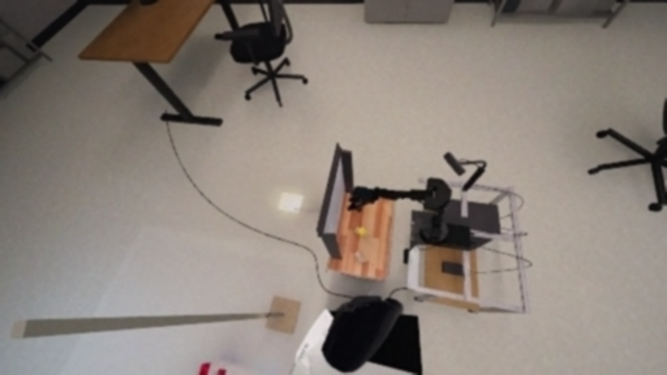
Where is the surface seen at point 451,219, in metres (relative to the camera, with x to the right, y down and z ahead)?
(0.526, 0.142, 1.073)

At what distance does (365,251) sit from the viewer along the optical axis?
1.085m

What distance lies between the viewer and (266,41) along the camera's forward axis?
78.66 inches

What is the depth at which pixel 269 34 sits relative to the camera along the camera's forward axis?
6.682 ft

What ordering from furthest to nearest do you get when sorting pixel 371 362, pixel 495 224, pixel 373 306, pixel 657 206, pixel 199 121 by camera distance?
pixel 199 121, pixel 657 206, pixel 495 224, pixel 371 362, pixel 373 306

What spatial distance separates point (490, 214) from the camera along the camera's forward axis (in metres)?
1.171

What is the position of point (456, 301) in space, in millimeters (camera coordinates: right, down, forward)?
(656, 607, 1280)

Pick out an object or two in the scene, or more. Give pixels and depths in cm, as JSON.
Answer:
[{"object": "black bag", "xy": [358, 320], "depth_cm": 88.2}]

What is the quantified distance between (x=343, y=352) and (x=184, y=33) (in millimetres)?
2195

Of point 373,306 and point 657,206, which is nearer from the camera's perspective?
point 373,306

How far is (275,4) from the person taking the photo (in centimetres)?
169.9

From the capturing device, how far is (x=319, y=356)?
3.167ft

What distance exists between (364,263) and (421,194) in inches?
18.05

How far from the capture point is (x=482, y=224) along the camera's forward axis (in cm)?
115.2

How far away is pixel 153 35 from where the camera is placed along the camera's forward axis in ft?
5.712

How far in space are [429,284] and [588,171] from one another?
1.460 m

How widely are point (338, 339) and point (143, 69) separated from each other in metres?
2.237

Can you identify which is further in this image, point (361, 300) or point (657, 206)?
point (657, 206)
